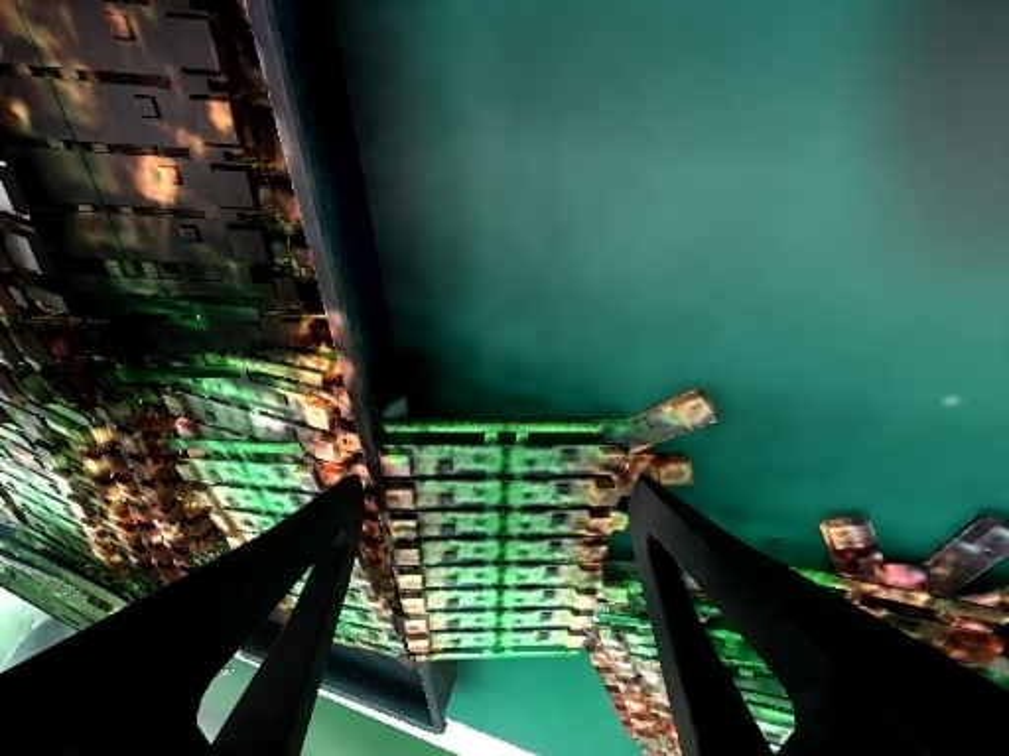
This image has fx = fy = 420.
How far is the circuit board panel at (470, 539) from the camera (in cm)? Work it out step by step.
Actual span ≈ 6.5 cm
Opposite edges: (396, 539), (610, 539)
Apparent span = 610 - 396 = 214 px
Distance = focal length · actual span / apparent span = 420 · 6.5 / 214 = 12.8 cm
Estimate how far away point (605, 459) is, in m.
0.11
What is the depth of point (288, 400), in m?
0.12
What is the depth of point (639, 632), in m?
0.12
